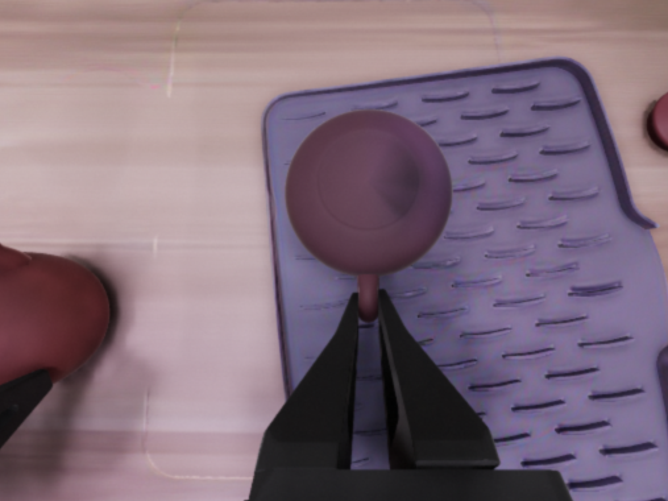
1. Not the pixel distance, the real one: how far is the spot at pixel (666, 116) from the spot at pixel (540, 351) in inches?
6.8 inches.
2. Range to the spot at pixel (331, 377) in inches?
3.2 inches.
3. What's the camera depth reading for the spot at pixel (452, 104) in inches?
6.6 inches.
4. Is the spot at pixel (540, 351) in front of the spot at pixel (63, 154), as seen from the camera?
Yes.
5. What's the depth to the spot at pixel (635, 263) in inches?
5.7 inches.
